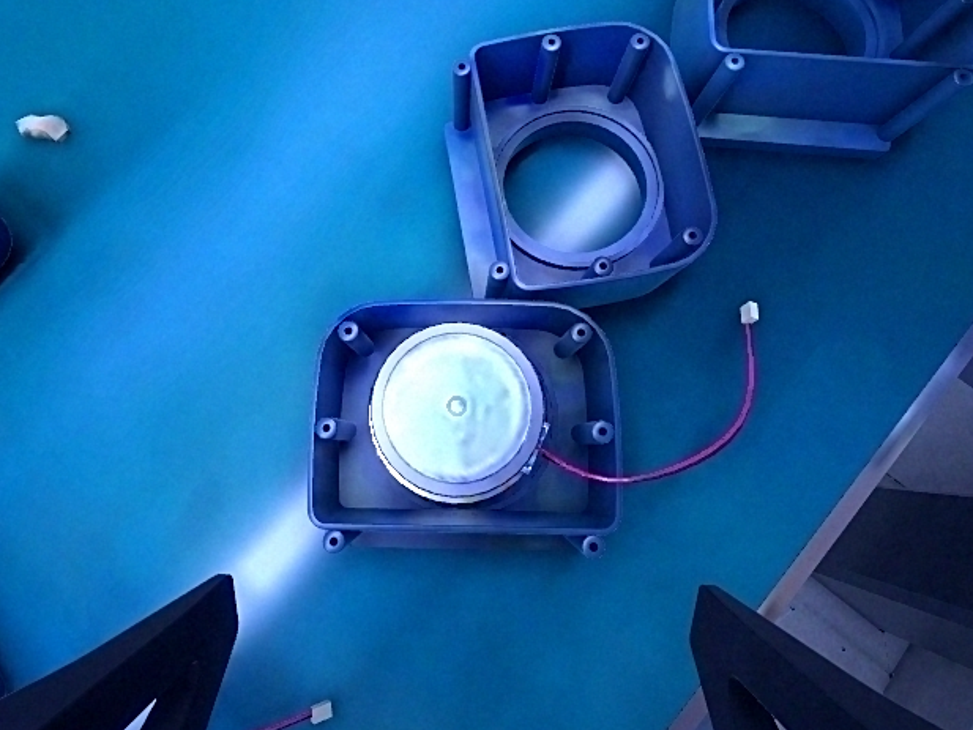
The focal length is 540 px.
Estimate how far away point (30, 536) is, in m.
0.172
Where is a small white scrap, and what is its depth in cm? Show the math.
Pixel: (40, 126)
Edges: (15, 123), (70, 131)
Size in pixels = √((70 − 15)² + (131 − 123)²) = 56 px
Actual size ≈ 2.0 cm
Depth = focal length × actual size ÷ size in pixels = 540 × 2.0 ÷ 56 = 19.3 cm
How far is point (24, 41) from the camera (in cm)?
21.0
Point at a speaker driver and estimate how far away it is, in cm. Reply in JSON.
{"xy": [456, 418], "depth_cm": 13.7}
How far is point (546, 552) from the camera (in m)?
0.166
